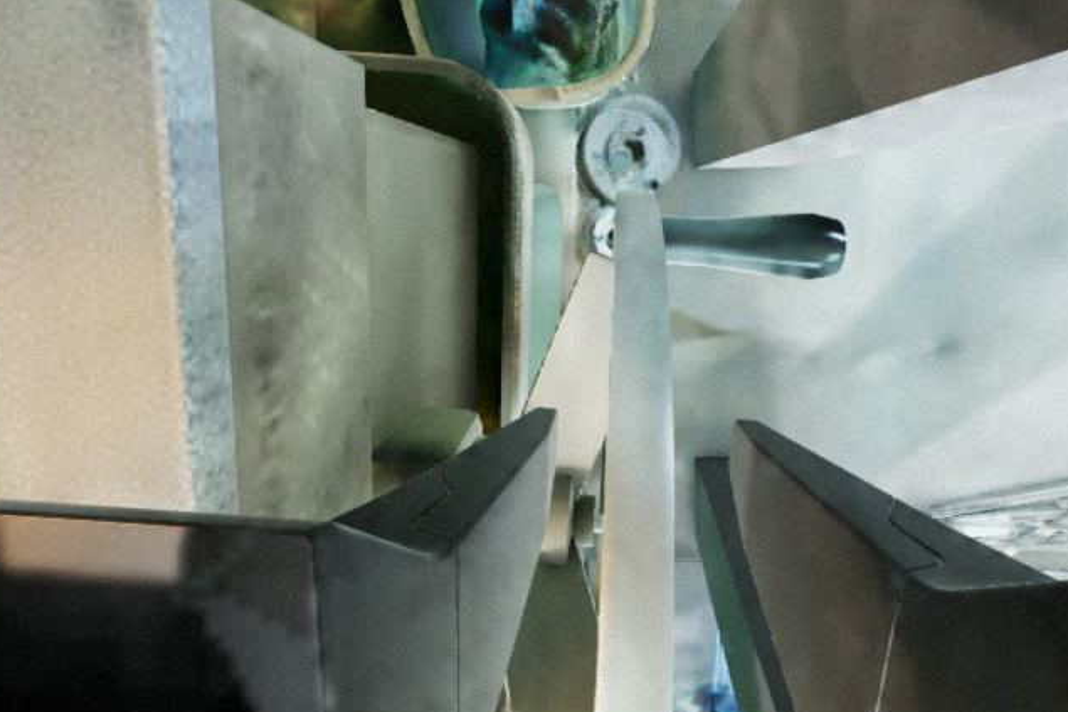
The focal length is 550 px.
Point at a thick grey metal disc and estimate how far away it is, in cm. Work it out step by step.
Location: (614, 128)
Edges: (576, 168), (666, 141)
Span in pixels = √((666 - 576)² + (168 - 141)²) = 94 px
Actual span ≈ 12.9 cm
Distance from the camera = focal length × actual span / span in pixels = 550 × 12.9 / 94 = 75.5 cm
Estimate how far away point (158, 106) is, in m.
0.092
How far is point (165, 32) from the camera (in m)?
0.091
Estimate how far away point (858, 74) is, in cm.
27.5
